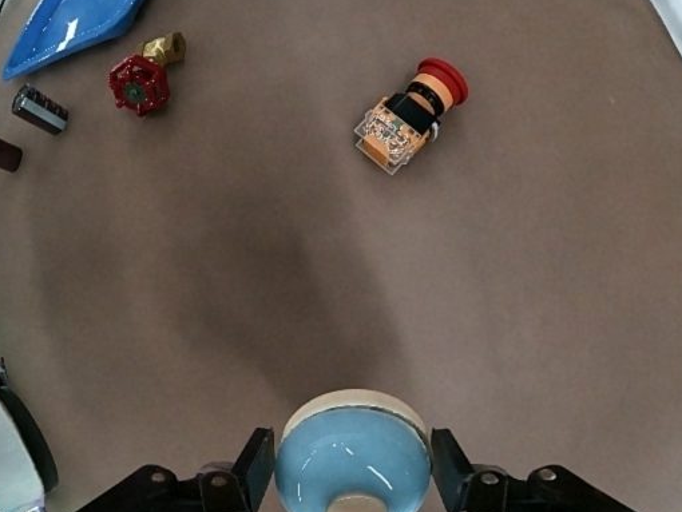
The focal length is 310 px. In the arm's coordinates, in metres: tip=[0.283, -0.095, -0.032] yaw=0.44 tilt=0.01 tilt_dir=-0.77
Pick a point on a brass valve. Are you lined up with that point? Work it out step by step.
Brass valve: at (150, 55)
Going straight down, the gripper lands at: (353, 393)
Offset right in the image ≈ -0.159 m
Offset up in the image ≈ 0.238 m
Image right, in the arm's axes = (cos(yaw), sin(yaw)) = (cos(0.44), sin(0.44)) = (0.905, 0.426)
Image up, in the arm's axes = (-sin(yaw), cos(yaw)) = (-0.426, 0.905)
Move = offset right × image right + offset up × image up = -0.159 × (0.905, 0.426) + 0.238 × (-0.426, 0.905) = (-0.245, 0.148) m
Target = tip + move = (0.283, -0.095) + (-0.245, 0.148) = (0.038, 0.053) m
Distance to move = √((-0.245)² + 0.148²) = 0.286 m
Lined up (within 0.02 m)? 0.286 ≥ 0.02, so no
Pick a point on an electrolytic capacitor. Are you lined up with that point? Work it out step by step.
Electrolytic capacitor: at (54, 118)
Going straight down, the gripper lands at: (353, 393)
Offset right in the image ≈ -0.281 m
Offset up in the image ≈ 0.208 m
Image right, in the arm's axes = (cos(yaw), sin(yaw)) = (cos(0.44), sin(0.44)) = (0.905, 0.426)
Image up, in the arm's axes = (-sin(yaw), cos(yaw)) = (-0.426, 0.905)
Move = offset right × image right + offset up × image up = -0.281 × (0.905, 0.426) + 0.208 × (-0.426, 0.905) = (-0.343, 0.069) m
Target = tip + move = (0.283, -0.095) + (-0.343, 0.069) = (-0.060, -0.026) m
Distance to move = √((-0.343)² + 0.069²) = 0.350 m
Lined up (within 0.02 m)? 0.350 ≥ 0.02, so no
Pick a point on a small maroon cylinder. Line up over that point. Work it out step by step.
Small maroon cylinder: at (10, 162)
Going straight down, the gripper lands at: (353, 393)
Offset right in the image ≈ -0.368 m
Offset up in the image ≈ 0.174 m
Image right, in the arm's axes = (cos(yaw), sin(yaw)) = (cos(0.44), sin(0.44)) = (0.905, 0.426)
Image up, in the arm's axes = (-sin(yaw), cos(yaw)) = (-0.426, 0.905)
Move = offset right × image right + offset up × image up = -0.368 × (0.905, 0.426) + 0.174 × (-0.426, 0.905) = (-0.407, 0.001) m
Target = tip + move = (0.283, -0.095) + (-0.407, 0.001) = (-0.124, -0.094) m
Distance to move = √((-0.407)² + 0.001²) = 0.407 m
Already lined up (within 0.02 m)? 0.407 ≥ 0.02, so no
